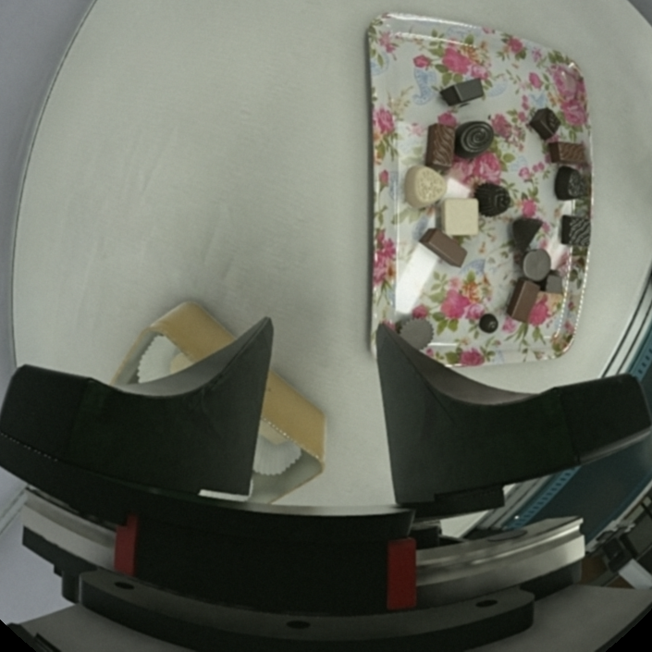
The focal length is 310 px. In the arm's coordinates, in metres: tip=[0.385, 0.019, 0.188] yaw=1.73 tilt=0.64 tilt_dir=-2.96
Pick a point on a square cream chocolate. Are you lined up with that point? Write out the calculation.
Square cream chocolate: at (460, 216)
Going straight down, the gripper lands at: (326, 270)
Offset right in the picture ≈ 0.099 m
Offset up in the picture ≈ 0.046 m
Picture right, in the arm's axes = (cos(yaw), sin(yaw)) = (cos(1.73), sin(1.73)) = (-0.159, 0.987)
Picture up, in the arm's axes = (-sin(yaw), cos(yaw)) = (-0.987, -0.159)
Move = offset right × picture right + offset up × picture up = 0.099 × (-0.159, 0.987) + 0.046 × (-0.987, -0.159) = (-0.061, 0.090) m
New position = tip + move = (0.385, 0.019) + (-0.061, 0.090) = (0.324, 0.109) m
Distance to move = √((-0.061)² + 0.090²) = 0.109 m
Lined up (within 0.02 m)? 0.109 ≥ 0.02, so no
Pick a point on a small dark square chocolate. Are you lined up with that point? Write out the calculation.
Small dark square chocolate: at (540, 125)
Going straight down, the gripper lands at: (326, 270)
Offset right in the picture ≈ 0.177 m
Offset up in the picture ≈ 0.132 m
Picture right, in the arm's axes = (cos(yaw), sin(yaw)) = (cos(1.73), sin(1.73)) = (-0.159, 0.987)
Picture up, in the arm's axes = (-sin(yaw), cos(yaw)) = (-0.987, -0.159)
Move = offset right × picture right + offset up × picture up = 0.177 × (-0.159, 0.987) + 0.132 × (-0.987, -0.159) = (-0.158, 0.154) m
New position = tip + move = (0.385, 0.019) + (-0.158, 0.154) = (0.227, 0.173) m
Distance to move = √((-0.158)² + 0.154²) = 0.221 m
Lined up (within 0.02 m)? 0.221 ≥ 0.02, so no
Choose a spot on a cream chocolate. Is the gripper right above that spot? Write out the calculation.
Cream chocolate: at (417, 194)
Going straight down, the gripper lands at: (326, 270)
Offset right in the picture ≈ 0.063 m
Offset up in the picture ≈ 0.060 m
Picture right, in the arm's axes = (cos(yaw), sin(yaw)) = (cos(1.73), sin(1.73)) = (-0.159, 0.987)
Picture up, in the arm's axes = (-sin(yaw), cos(yaw)) = (-0.987, -0.159)
Move = offset right × picture right + offset up × picture up = 0.063 × (-0.159, 0.987) + 0.060 × (-0.987, -0.159) = (-0.069, 0.053) m
New position = tip + move = (0.385, 0.019) + (-0.069, 0.053) = (0.316, 0.072) m
Distance to move = √((-0.069)² + 0.053²) = 0.087 m
Lined up (within 0.02 m)? 0.087 ≥ 0.02, so no
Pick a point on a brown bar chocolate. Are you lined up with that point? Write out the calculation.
Brown bar chocolate: at (439, 149)
Going straight down, the gripper lands at: (326, 270)
Offset right in the picture ≈ 0.082 m
Offset up in the picture ≈ 0.095 m
Picture right, in the arm's axes = (cos(yaw), sin(yaw)) = (cos(1.73), sin(1.73)) = (-0.159, 0.987)
Picture up, in the arm's axes = (-sin(yaw), cos(yaw)) = (-0.987, -0.159)
Move = offset right × picture right + offset up × picture up = 0.082 × (-0.159, 0.987) + 0.095 × (-0.987, -0.159) = (-0.107, 0.066) m
New position = tip + move = (0.385, 0.019) + (-0.107, 0.066) = (0.278, 0.085) m
Distance to move = √((-0.107)² + 0.066²) = 0.126 m
Lined up (within 0.02 m)? 0.126 ≥ 0.02, so no
